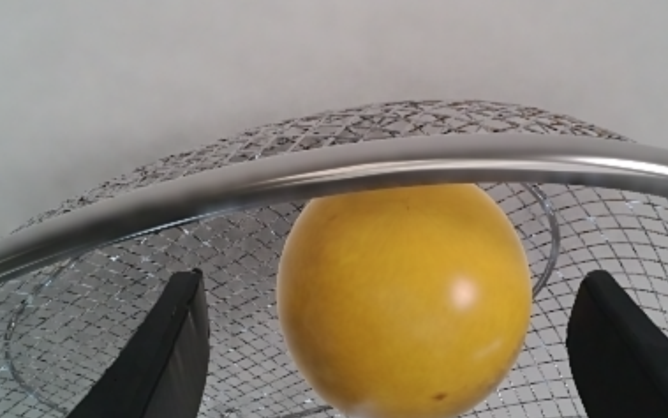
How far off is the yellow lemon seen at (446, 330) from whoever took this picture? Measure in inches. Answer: 4.6in
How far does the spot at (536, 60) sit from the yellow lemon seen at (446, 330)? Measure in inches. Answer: 2.9in
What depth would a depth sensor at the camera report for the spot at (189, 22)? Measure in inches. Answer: 5.6in
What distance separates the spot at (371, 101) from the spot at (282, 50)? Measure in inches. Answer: 1.1in
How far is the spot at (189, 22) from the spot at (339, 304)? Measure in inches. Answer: 2.9in
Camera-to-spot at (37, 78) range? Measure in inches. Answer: 6.0in
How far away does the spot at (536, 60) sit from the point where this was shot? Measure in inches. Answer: 5.9in
